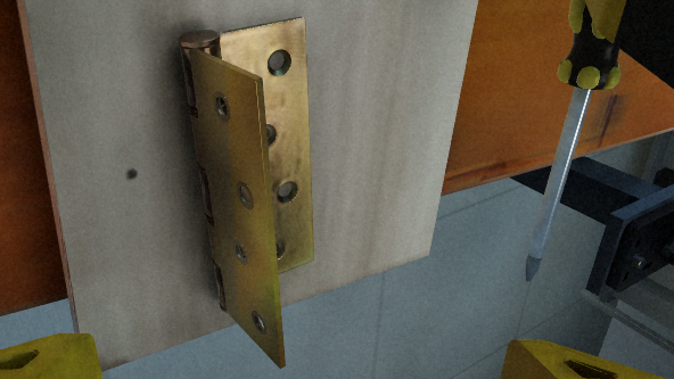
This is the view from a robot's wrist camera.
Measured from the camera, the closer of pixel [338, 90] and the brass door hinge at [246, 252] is the brass door hinge at [246, 252].
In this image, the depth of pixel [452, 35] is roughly twenty-three centimetres.
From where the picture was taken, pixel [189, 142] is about eighteen centimetres away.
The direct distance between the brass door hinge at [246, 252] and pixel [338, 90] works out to seven centimetres.
